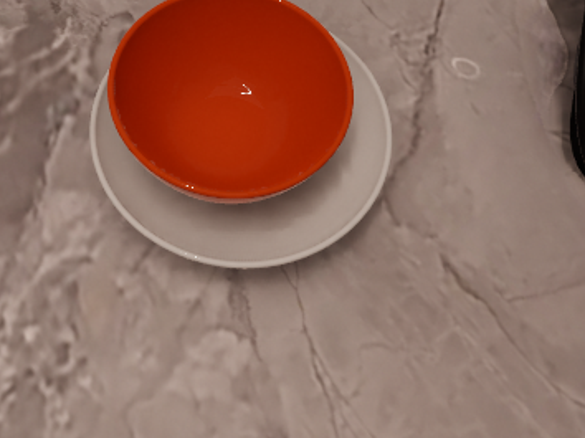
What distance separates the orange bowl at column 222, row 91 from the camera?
Approximately 31.2 cm.
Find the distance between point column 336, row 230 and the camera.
Approximately 27.5 cm.
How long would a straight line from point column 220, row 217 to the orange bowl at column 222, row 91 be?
Approximately 7.3 cm.
